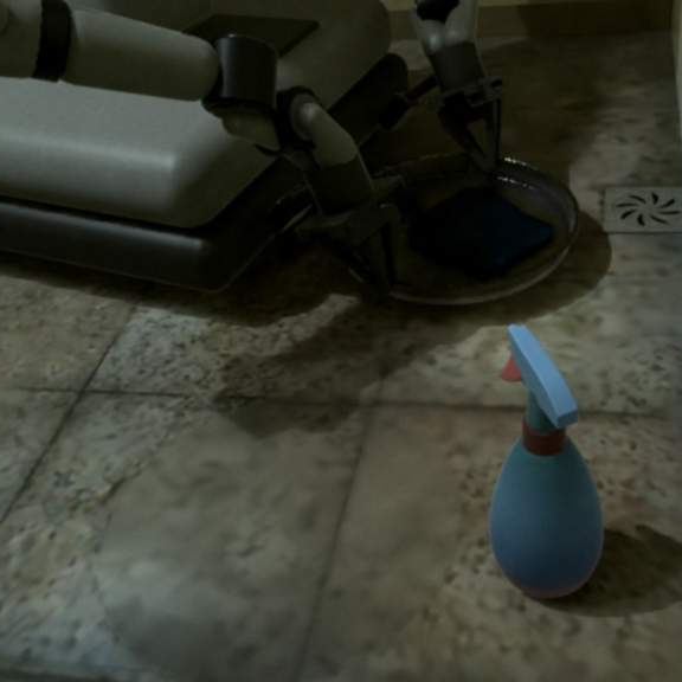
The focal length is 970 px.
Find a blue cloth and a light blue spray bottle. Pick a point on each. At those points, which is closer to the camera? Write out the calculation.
Blue cloth: pixel (457, 233), depth ≈ 105.7 cm
Light blue spray bottle: pixel (539, 559), depth ≈ 68.2 cm
Comparison: 68.2 < 105.7
Answer: light blue spray bottle
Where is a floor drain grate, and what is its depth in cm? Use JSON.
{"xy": [655, 214], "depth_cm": 110.9}
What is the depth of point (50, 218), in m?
1.048
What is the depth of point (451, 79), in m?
1.108
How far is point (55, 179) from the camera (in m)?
1.001
